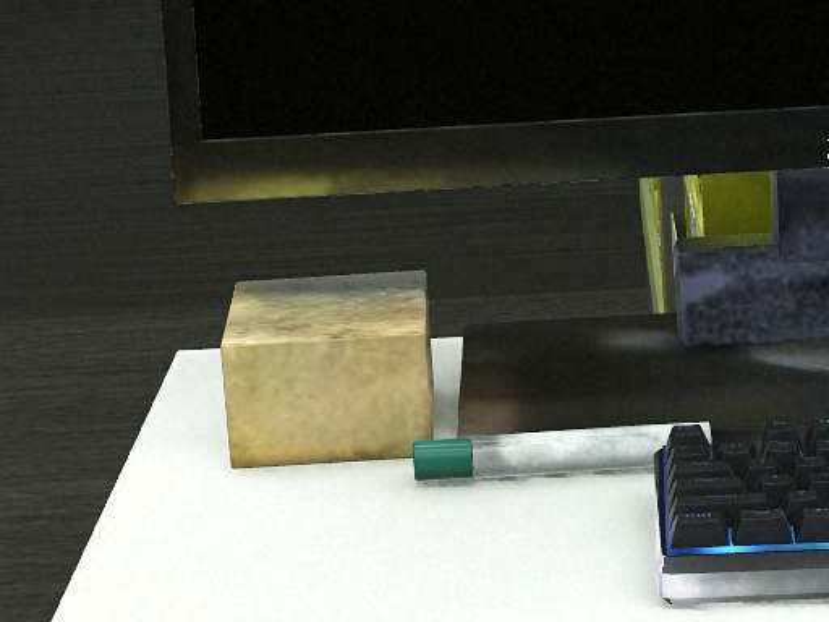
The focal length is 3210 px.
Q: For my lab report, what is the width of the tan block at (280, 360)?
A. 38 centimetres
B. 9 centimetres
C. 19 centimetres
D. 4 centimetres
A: B. 9 centimetres
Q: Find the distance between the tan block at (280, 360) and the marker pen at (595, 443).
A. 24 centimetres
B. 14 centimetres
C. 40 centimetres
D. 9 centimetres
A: B. 14 centimetres
